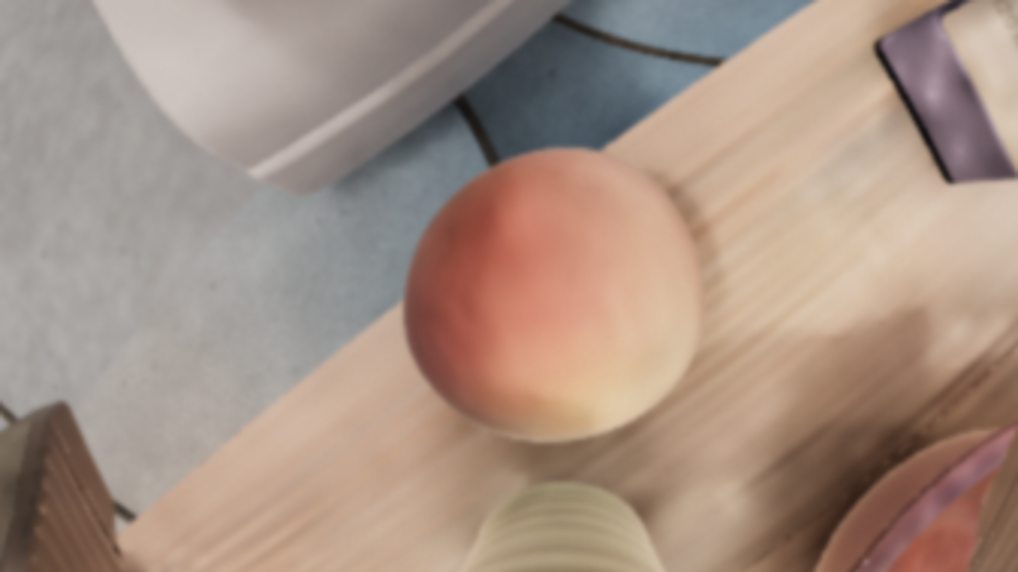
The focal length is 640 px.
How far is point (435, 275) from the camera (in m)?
0.136
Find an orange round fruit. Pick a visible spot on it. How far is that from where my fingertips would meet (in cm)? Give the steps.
Where the fingertips would meet: at (536, 432), depth ~ 10.4 cm
Orange round fruit: at (519, 287), depth ~ 12.7 cm
Ahead = object depth - fingertip depth = 12.7 - 10.4 = 2.3 cm
Right of the fingertips ~ -0.4 cm
Down from the fingertips ~ -2.4 cm
Distance = sqrt(ahead**2 + right**2 + down**2) = sqrt(2.3**2 + (-0.4)**2 + (-2.4)**2) = 3.3 cm
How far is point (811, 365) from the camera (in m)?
0.201
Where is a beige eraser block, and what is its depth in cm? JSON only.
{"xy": [1013, 112], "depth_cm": 14.9}
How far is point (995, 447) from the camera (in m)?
0.135
